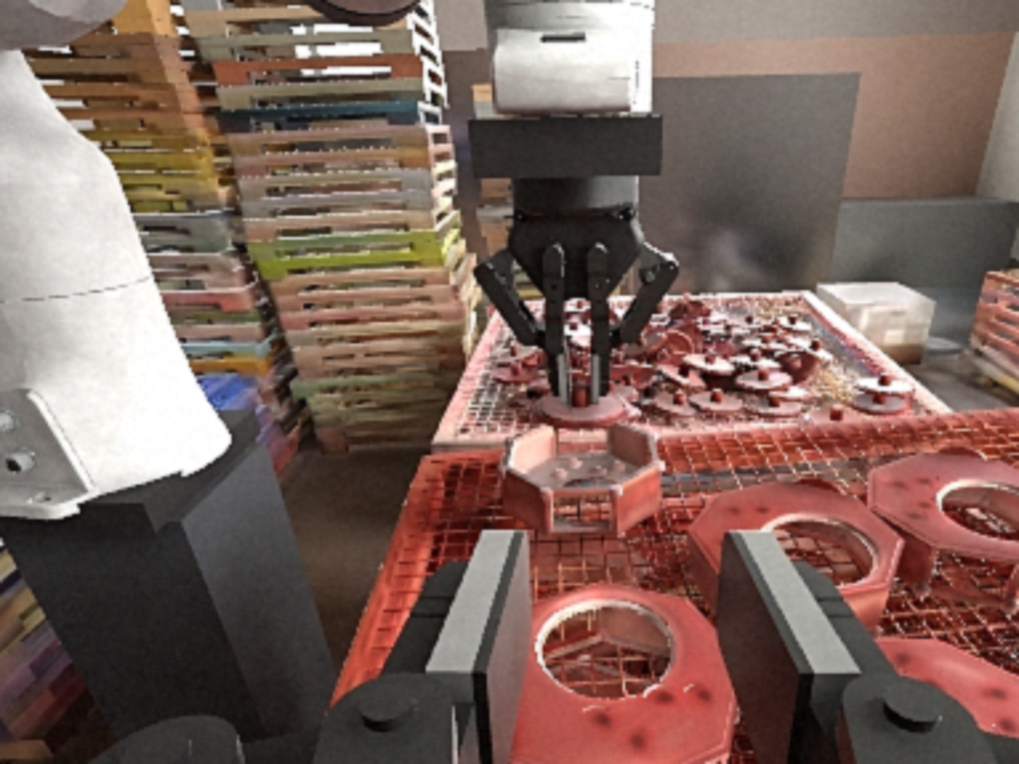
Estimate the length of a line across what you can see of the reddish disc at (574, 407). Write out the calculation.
True size ≈ 6.8 cm
Endpoints: (532, 407), (629, 407)
Size in pixels = 629 - 532 = 97 px
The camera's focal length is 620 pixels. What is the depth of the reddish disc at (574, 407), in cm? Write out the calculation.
Depth = focal length · true size / size in pixels = 620 · 6.8 / 97 = 43.5 cm
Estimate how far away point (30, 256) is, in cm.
39.3
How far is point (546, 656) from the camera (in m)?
0.335
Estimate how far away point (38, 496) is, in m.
0.445
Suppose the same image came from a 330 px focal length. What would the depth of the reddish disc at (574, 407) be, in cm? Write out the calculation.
Depth = focal length · true size / size in pixels = 330 · 6.8 / 97 = 23.1 cm
